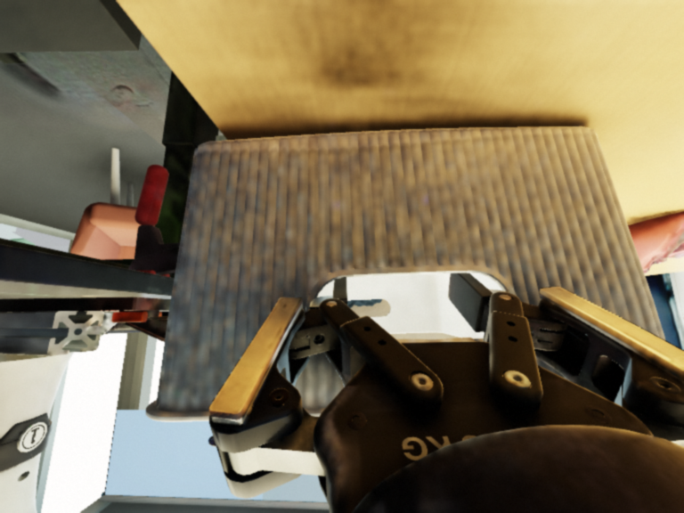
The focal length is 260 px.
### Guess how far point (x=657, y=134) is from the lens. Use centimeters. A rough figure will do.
Its depth is about 18 cm.

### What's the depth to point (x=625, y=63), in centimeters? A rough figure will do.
13 cm or so.

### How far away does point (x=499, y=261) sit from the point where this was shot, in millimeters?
141 mm, roughly.

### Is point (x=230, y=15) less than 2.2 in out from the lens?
nope

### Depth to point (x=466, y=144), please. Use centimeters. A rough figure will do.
Point (x=466, y=144) sits about 16 cm away.

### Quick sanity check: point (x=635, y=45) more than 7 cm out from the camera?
yep

